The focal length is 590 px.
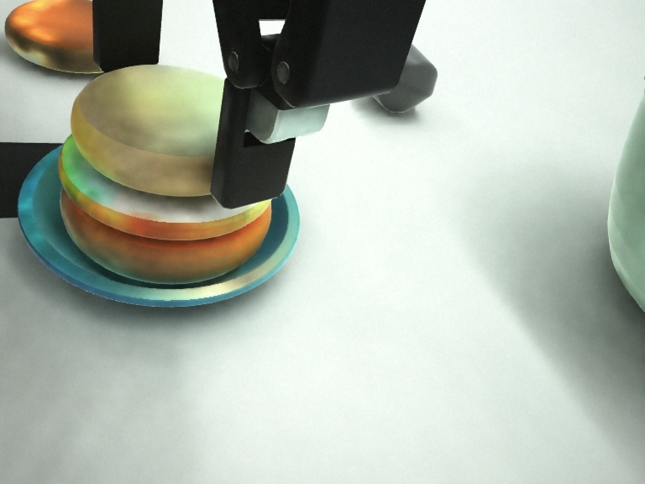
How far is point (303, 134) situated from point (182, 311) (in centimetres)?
7.7

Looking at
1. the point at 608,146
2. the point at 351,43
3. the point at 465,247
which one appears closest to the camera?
the point at 351,43

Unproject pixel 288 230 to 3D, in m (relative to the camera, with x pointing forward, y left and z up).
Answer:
(0.208, 0.012, 0.004)

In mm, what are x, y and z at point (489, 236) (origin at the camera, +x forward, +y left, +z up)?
(262, -74, 2)

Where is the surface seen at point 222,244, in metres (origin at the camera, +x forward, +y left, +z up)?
(0.185, 0.031, -0.001)

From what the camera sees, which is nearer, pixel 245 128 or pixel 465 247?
pixel 245 128

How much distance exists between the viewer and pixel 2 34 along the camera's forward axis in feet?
0.983

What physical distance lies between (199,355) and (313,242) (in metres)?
0.071

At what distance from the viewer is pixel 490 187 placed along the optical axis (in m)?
0.295

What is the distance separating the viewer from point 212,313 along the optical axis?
19.3 cm

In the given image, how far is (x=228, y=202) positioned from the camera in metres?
0.161

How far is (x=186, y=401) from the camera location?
0.547 feet

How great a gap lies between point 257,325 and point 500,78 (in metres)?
0.296

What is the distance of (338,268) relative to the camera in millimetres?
224

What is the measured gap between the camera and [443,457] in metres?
0.172

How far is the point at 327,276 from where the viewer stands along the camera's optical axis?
0.219m

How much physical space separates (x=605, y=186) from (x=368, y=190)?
0.476 feet

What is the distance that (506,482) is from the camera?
170 mm

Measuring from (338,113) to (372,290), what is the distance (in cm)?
13.1

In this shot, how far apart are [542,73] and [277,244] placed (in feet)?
1.047

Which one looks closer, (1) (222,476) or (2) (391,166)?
(1) (222,476)

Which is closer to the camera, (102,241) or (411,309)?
(102,241)

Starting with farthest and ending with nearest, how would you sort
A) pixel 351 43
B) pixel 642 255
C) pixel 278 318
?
1. pixel 642 255
2. pixel 278 318
3. pixel 351 43
